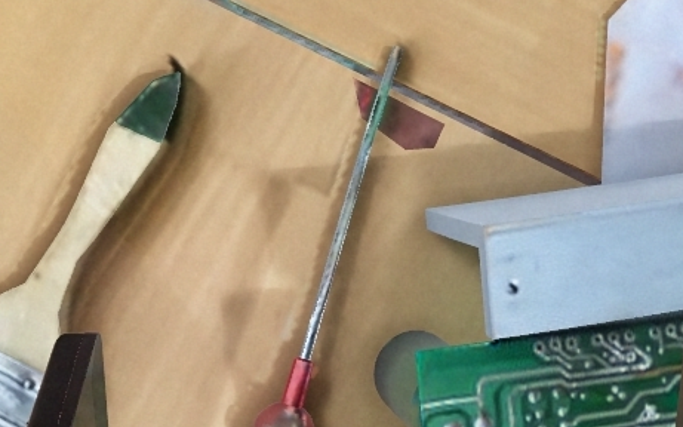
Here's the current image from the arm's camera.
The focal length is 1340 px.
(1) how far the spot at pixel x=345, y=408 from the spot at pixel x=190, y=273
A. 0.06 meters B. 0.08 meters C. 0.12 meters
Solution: B
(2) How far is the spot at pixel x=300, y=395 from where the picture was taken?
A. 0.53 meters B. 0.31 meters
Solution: A
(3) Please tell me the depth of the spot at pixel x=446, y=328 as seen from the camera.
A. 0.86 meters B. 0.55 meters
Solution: B
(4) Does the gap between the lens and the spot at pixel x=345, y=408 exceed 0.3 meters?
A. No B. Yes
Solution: B
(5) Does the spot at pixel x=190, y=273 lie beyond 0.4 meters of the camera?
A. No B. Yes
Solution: B
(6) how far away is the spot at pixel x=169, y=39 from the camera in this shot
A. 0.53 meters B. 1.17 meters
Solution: A
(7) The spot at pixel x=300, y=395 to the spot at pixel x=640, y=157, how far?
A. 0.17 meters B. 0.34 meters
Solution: A
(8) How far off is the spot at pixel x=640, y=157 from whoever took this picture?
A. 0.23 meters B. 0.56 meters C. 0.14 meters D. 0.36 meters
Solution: B
